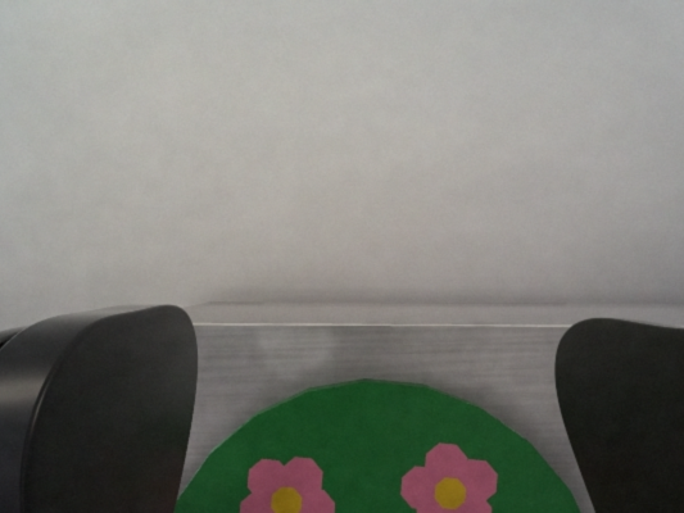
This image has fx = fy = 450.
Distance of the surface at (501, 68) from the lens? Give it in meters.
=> ~0.224 meters
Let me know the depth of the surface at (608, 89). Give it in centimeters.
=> ~22.4 centimeters
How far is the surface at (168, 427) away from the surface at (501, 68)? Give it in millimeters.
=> ~223 millimeters
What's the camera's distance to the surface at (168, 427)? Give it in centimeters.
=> ~6.7 centimeters
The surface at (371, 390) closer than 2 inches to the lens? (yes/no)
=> no
